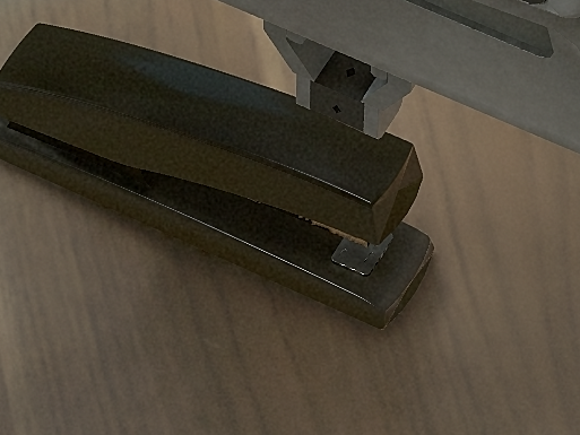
Depth to the black stapler near [274, 196], please. I need it in feet. Answer: About 4.0 ft
Could you work out the distance between the black stapler near [274, 196] and the surface at [431, 162]? I need it in feet. Answer: About 0.3 ft
Estimate the distance between the camera and the surface at [198, 349]. I need it in feet. Answer: About 4.0 ft
